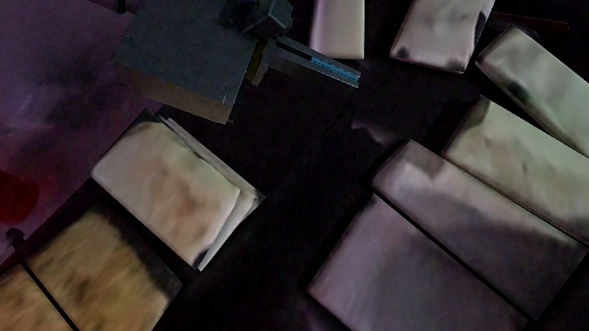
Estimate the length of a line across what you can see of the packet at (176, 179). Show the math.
Real size ≈ 8.9 cm
Edges: (140, 221), (199, 154)
Size in the image = √((199 - 140)² + (221 - 154)²) = 89 px
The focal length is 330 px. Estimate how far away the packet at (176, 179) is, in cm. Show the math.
Depth = focal length × real size / size in the image = 330 × 8.9 / 89 = 33.0 cm
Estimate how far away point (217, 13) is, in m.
0.25
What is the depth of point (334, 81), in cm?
28.4
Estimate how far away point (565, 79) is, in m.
0.36
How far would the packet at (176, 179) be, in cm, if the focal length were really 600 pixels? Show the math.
Depth = focal length × real size / size in the image = 600 × 8.9 / 89 = 60.0 cm
